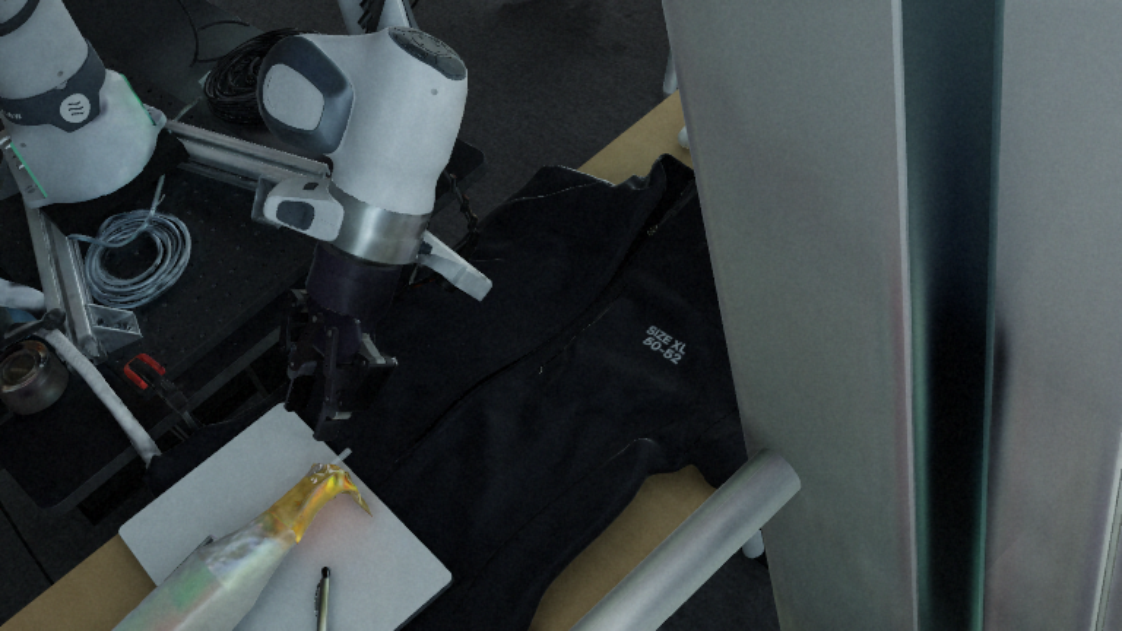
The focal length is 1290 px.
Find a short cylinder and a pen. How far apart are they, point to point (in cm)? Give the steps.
Short cylinder: pixel (32, 383), depth ≈ 131.8 cm
Pen: pixel (320, 624), depth ≈ 110.8 cm
Difference across the image ≈ 38.7 cm
Depth difference = 131.8 - 110.8 = 21.0 cm
Total distance = sqrt(difference across the image^2 + depth difference^2) = sqrt(38.7^2 + 21.0^2) = 44.0 cm
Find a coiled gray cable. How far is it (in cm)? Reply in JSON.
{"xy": [157, 288], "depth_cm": 139.1}
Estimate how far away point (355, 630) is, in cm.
110.7
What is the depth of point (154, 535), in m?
1.229
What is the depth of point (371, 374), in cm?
107.3
